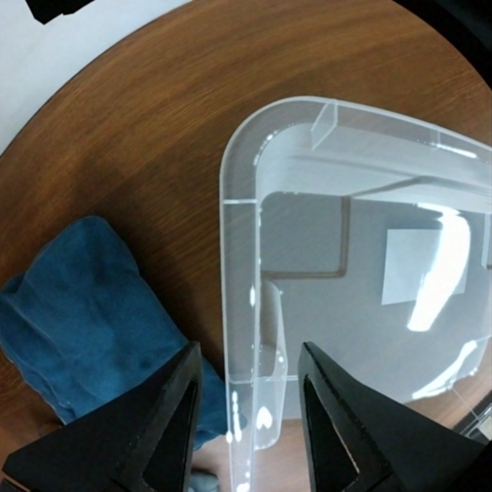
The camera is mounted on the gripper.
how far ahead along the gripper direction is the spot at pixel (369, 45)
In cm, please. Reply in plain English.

About 17.2 cm.

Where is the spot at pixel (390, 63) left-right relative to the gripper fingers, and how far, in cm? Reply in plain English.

14.8 cm right.

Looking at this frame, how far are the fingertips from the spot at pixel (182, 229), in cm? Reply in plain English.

Around 13.3 cm, I'd say.

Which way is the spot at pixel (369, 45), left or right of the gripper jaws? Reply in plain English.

It's right for the spot at pixel (369, 45).

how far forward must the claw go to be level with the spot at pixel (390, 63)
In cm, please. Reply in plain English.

16.9 cm forward.

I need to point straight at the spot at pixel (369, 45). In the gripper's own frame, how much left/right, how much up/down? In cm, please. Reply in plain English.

Go 12.5 cm right and 20.7 cm up.

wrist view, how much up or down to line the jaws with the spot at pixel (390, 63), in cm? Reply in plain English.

Shift 19.0 cm up to line up.

